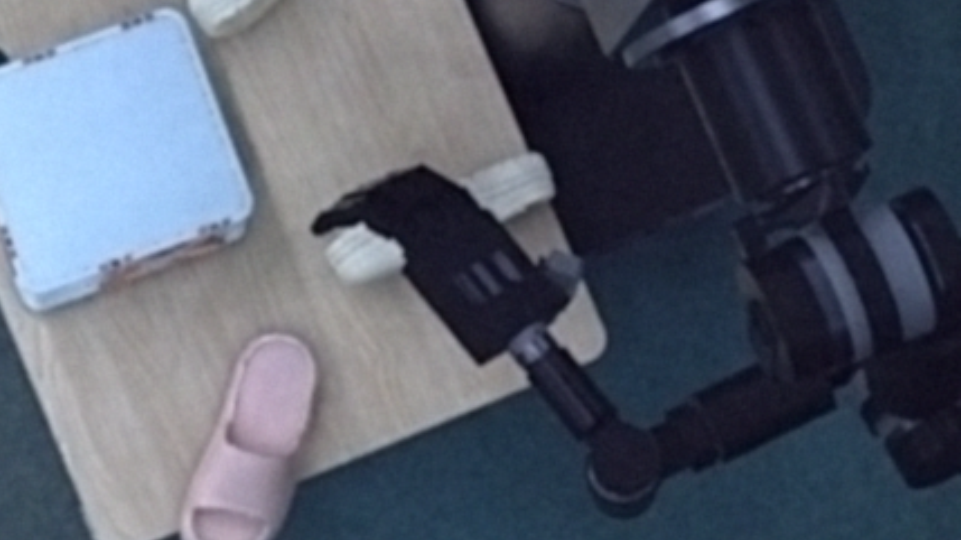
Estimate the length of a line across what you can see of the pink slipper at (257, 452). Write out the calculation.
True span ≈ 10.1 cm
Opposite edges: (212, 435), (299, 468)
Span in the image = √((299 - 212)² + (468 - 435)²) = 93 px
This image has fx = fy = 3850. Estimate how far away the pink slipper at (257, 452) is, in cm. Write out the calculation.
Distance from the camera = focal length × true span / span in the image = 3850 × 10.1 / 93 = 418.1 cm
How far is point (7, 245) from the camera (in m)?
4.055
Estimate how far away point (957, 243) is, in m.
3.424
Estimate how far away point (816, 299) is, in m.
3.415
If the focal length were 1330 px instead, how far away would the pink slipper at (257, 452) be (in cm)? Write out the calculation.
Distance from the camera = focal length × true span / span in the image = 1330 × 10.1 / 93 = 144.4 cm
